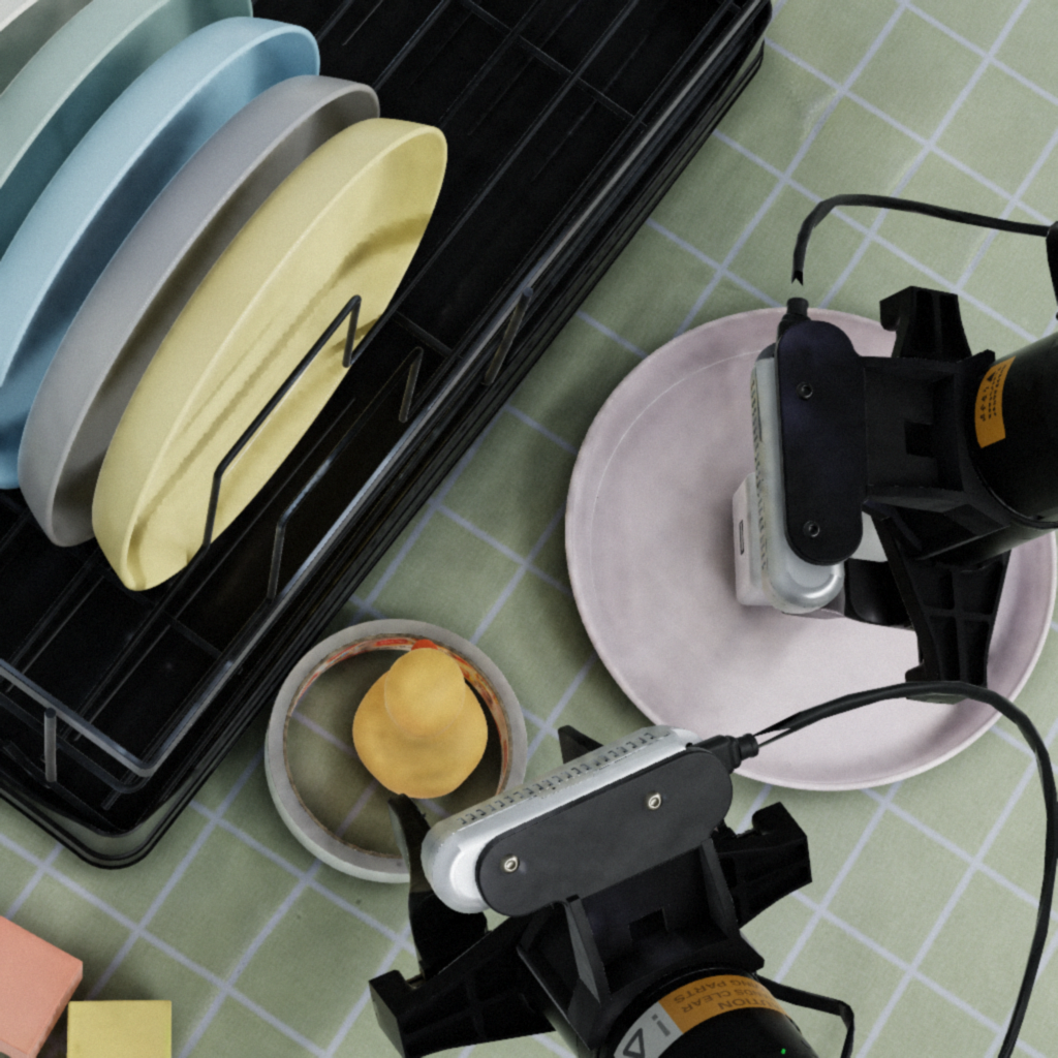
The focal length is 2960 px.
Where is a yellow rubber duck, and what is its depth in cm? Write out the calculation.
Position in the image: (421, 720)
Edges: (376, 680), (470, 774)
Span in pixels = √((470 − 376)² + (774 − 680)²) = 133 px
Physical span ≈ 4.7 cm
Depth = focal length × physical span ÷ span in pixels = 2960 × 4.7 ÷ 133 = 104.6 cm
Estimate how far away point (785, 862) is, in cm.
93.4
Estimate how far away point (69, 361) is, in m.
0.905
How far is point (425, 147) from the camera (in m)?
0.998
